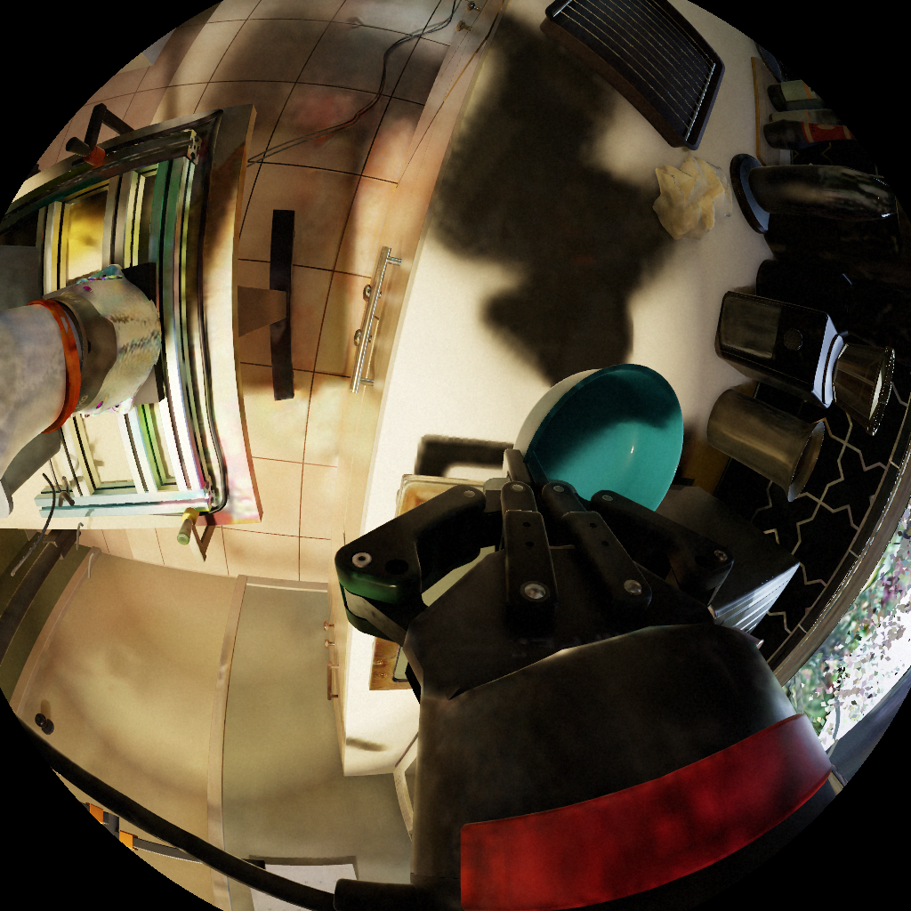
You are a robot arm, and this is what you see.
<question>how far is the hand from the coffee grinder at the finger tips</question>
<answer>17.2 inches</answer>
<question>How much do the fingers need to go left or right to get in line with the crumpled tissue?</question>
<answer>10.7 inches to the right</answer>
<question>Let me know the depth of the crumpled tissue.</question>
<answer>11.3 inches</answer>
